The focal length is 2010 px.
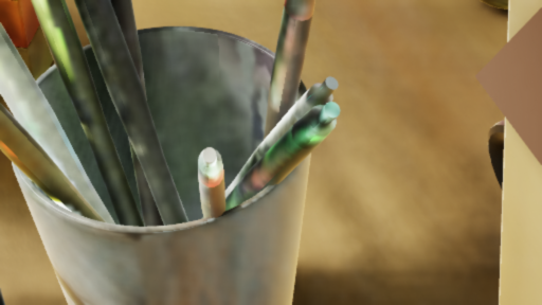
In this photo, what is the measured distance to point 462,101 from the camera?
63.8cm

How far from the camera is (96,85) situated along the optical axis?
541mm

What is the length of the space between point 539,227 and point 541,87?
0.021 meters

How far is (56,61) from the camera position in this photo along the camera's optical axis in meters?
0.525

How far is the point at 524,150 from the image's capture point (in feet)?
0.726

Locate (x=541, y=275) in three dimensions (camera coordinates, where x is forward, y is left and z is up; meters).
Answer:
(0.227, -0.030, -0.014)

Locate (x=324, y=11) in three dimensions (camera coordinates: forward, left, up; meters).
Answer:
(0.675, -0.018, 0.047)

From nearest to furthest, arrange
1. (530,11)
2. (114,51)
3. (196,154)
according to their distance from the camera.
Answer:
(530,11) → (114,51) → (196,154)

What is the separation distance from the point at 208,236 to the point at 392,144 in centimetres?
15.0

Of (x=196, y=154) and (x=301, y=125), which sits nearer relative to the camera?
(x=301, y=125)

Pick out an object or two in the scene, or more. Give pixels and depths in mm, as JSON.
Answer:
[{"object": "pen", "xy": [89, 104], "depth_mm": 527}]

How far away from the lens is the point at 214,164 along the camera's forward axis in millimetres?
440

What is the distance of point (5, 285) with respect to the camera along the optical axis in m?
0.590

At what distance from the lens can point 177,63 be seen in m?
0.544

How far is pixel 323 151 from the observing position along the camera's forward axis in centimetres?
62.4

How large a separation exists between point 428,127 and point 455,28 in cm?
5.0

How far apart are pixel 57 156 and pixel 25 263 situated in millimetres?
88

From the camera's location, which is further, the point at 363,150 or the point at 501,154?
the point at 363,150
